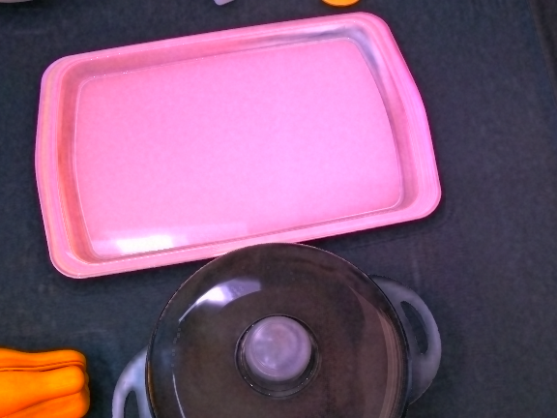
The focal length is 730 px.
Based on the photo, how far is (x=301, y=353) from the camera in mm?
291

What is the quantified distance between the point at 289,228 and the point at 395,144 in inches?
3.27

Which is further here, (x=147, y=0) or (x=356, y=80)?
(x=147, y=0)

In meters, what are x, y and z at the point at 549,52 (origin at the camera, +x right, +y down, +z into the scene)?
(0.173, -0.100, 0.461)

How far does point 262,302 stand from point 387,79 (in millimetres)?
190

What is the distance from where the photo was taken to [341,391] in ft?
0.981

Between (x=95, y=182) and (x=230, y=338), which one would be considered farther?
(x=95, y=182)

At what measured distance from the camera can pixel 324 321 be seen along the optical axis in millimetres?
312

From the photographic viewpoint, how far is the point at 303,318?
0.312m

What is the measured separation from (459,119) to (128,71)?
0.207 meters

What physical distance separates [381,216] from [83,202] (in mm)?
168

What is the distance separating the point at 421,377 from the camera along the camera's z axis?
1.064 ft

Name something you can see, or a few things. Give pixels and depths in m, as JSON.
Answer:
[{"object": "shallow pink toy tray", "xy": [170, 177], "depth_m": 0.422}]

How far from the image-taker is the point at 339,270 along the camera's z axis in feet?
1.064

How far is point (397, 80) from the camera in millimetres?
439

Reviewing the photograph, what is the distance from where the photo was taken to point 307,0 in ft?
1.583

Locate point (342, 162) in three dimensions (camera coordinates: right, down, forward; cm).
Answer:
(3.8, -2.7, 42.5)

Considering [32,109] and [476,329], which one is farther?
[32,109]
